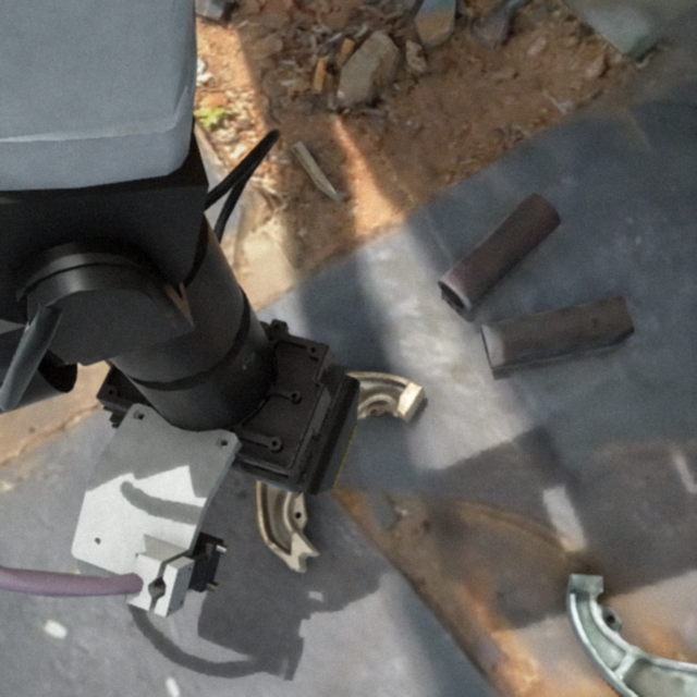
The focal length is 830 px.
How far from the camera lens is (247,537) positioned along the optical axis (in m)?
0.490

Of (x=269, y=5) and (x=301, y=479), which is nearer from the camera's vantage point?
(x=301, y=479)

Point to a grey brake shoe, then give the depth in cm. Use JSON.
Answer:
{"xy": [626, 664], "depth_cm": 41.7}

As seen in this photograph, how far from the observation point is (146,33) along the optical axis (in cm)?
16.0

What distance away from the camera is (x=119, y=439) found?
0.356m

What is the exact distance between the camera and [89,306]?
204 millimetres

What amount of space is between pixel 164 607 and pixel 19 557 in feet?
0.776

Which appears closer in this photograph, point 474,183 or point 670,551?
point 670,551

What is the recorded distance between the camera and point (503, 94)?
1.911ft

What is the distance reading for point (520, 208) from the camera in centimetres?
49.8

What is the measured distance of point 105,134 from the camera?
174 millimetres

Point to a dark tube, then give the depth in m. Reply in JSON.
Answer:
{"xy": [501, 257], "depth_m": 0.490}

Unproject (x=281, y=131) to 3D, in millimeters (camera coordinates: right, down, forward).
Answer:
(-48, -154, 593)

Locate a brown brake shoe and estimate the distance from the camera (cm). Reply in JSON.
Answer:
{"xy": [284, 505], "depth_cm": 47.1}

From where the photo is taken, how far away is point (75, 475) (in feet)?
1.706

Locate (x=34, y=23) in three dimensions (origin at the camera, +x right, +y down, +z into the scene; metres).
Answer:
(-0.057, -0.058, 0.150)

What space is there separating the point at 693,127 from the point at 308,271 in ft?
0.845

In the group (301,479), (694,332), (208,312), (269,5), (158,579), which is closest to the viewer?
(208,312)

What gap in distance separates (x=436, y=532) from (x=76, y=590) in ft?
0.744

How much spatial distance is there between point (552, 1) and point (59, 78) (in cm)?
49.5
